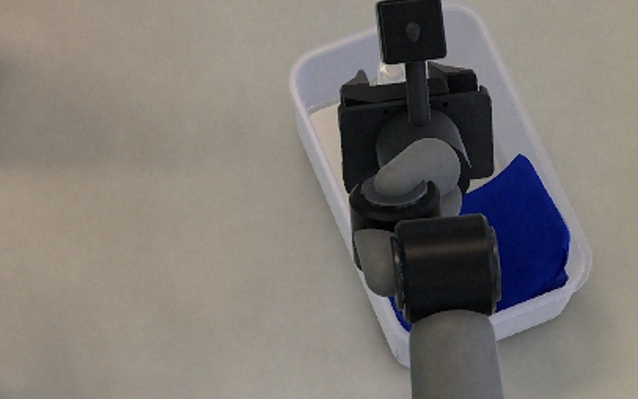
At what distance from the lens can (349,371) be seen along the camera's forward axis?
5.883ft

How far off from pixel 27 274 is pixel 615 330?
0.43 m

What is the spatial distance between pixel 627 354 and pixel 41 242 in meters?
0.44

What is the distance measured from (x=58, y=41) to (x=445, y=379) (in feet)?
1.70

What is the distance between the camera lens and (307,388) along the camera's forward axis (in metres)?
1.79

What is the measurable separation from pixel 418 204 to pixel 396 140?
3.43 inches

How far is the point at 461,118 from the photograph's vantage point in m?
1.65

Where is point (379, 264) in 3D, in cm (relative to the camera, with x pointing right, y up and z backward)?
(3.7, -4.0, -151.2)

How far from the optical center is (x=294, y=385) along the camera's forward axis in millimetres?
1789

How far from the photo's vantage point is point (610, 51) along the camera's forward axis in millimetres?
1878

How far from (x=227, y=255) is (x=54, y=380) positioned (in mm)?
155

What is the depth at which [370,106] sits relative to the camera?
163.8 cm

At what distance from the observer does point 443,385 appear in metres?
1.49

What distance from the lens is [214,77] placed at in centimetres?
186.4

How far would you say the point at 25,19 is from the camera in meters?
1.88

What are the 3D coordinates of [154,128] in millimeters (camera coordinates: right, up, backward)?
(-122, 53, -1850)

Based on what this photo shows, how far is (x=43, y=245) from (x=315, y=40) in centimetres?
25.8

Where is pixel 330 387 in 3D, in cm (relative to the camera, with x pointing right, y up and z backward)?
(0.9, -13.6, -178.9)
